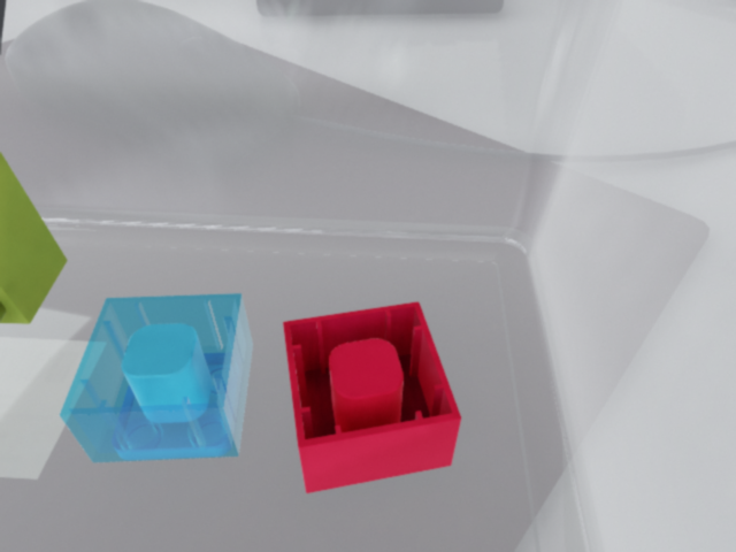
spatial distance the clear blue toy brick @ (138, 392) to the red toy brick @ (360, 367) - 4.8 cm
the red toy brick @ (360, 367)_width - 3.2 cm
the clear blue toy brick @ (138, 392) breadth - 3.7 cm
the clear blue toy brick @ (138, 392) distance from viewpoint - 12.0 cm
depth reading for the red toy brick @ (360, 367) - 11.7 cm
